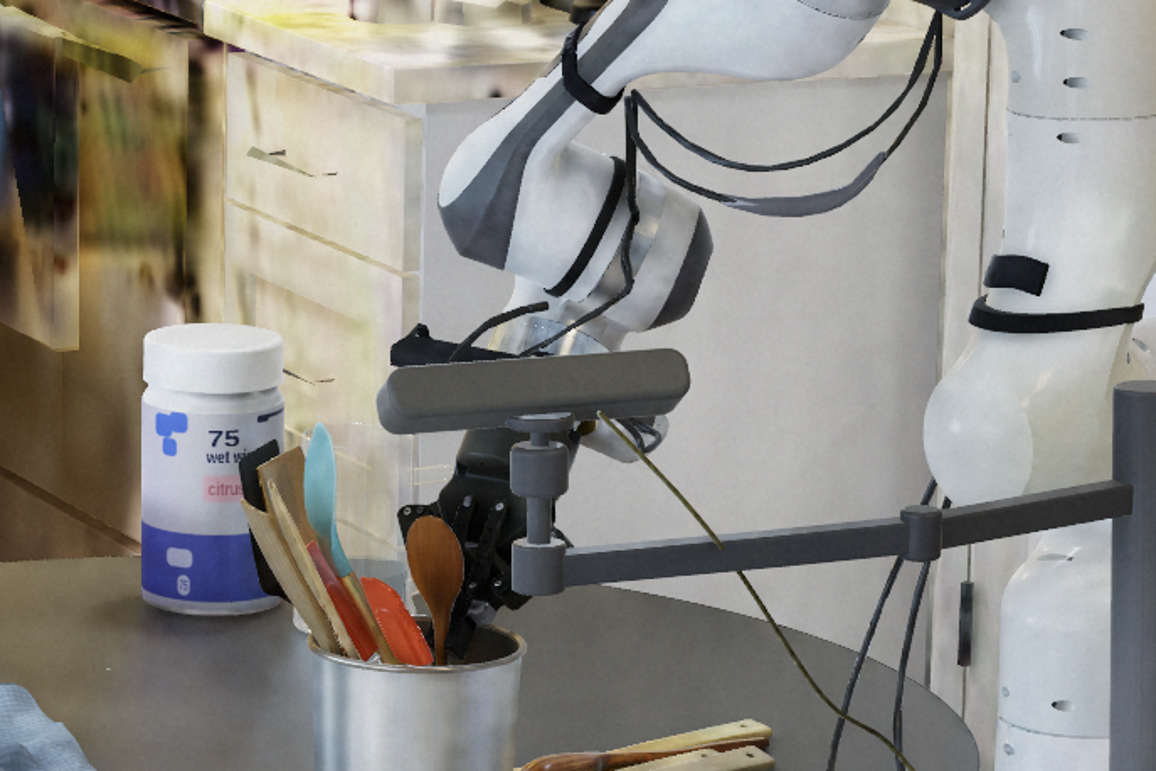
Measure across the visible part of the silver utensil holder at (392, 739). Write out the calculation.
Actual size ≈ 13.1 cm
Edges: (314, 768), (514, 761)
Size in the image = √((514 - 314)² + (768 - 761)²) = 200 px
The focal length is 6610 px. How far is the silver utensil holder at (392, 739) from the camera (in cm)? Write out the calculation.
Distance from the camera = focal length × actual size / size in the image = 6610 × 13.1 / 200 = 433.0 cm
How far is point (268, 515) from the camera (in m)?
4.266
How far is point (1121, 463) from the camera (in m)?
3.740
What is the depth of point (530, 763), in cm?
457.5
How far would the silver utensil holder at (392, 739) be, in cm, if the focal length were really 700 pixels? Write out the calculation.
Distance from the camera = focal length × actual size / size in the image = 700 × 13.1 / 200 = 45.9 cm
